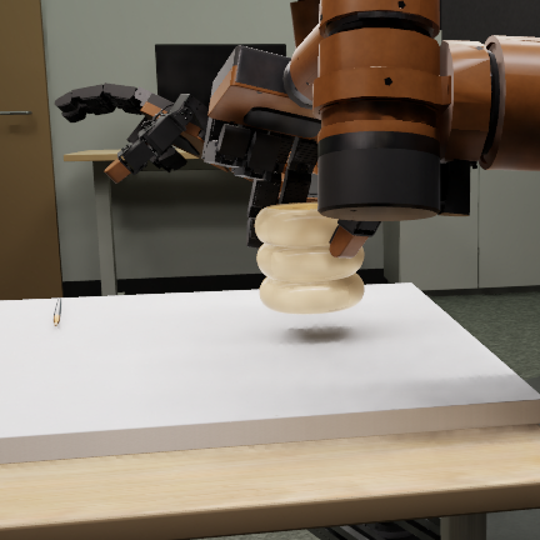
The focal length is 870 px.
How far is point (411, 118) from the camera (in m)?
0.526
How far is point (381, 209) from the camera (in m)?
0.528
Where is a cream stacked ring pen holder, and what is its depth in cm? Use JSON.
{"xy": [294, 259], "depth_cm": 80.0}
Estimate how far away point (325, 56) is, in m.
0.539
